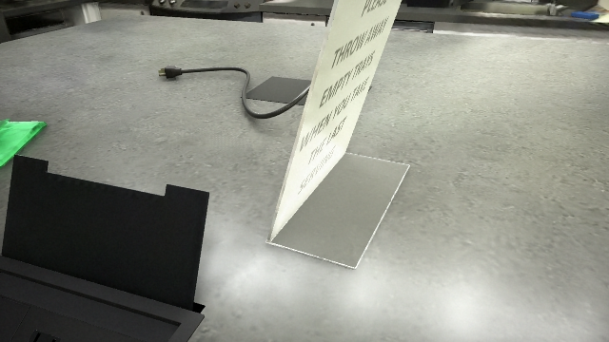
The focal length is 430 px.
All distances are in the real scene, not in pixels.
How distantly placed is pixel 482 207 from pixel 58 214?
1.342 feet

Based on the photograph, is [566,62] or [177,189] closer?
[177,189]

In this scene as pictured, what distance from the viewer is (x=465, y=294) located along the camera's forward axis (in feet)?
1.125

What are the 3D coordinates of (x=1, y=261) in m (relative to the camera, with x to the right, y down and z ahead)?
(-0.268, 0.080, 0.378)

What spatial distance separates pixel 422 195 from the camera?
0.472 m

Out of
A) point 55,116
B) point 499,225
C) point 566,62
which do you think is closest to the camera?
point 499,225

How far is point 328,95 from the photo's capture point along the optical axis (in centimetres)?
35.3

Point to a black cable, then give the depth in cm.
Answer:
(175,71), 84.0 cm

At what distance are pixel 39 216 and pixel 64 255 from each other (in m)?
0.043

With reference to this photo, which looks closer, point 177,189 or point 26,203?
point 177,189

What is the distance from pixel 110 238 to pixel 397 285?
0.787ft

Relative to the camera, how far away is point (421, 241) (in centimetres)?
40.2

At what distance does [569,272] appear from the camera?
14.37 inches

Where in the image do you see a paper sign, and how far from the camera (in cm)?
[335, 204], 45.3 cm

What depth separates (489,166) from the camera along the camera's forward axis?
52.8 cm

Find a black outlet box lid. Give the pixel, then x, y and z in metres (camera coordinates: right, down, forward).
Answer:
[103,248], at (-0.168, 0.065, 0.356)

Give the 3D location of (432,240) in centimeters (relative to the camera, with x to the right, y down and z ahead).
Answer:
(12.1, 6.6, 40.3)

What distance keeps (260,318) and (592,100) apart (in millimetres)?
706

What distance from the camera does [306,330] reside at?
31.3 centimetres

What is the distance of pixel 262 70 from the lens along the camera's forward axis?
0.895m
